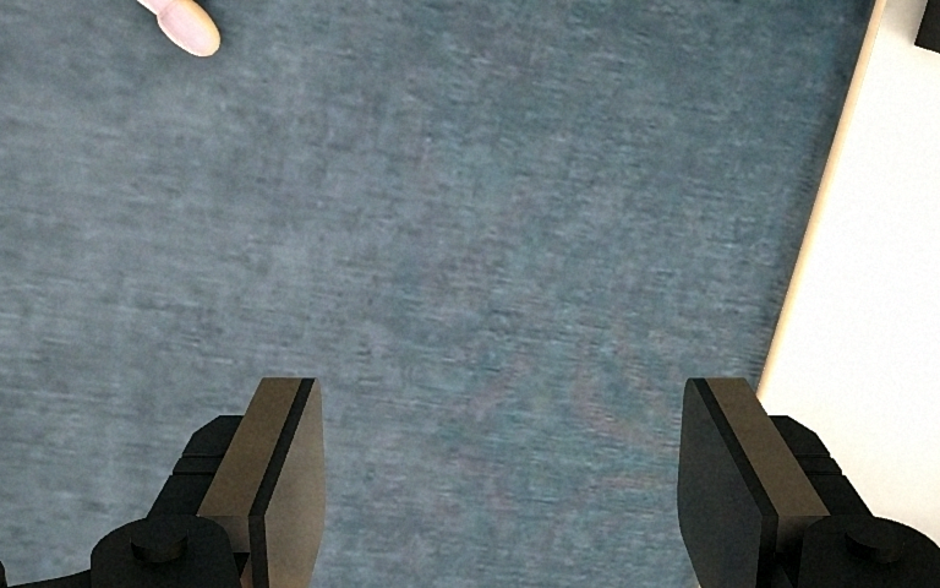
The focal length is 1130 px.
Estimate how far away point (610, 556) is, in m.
0.420
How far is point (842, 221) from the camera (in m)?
0.752
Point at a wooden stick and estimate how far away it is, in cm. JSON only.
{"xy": [192, 26], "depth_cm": 33.8}
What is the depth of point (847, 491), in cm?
12.0
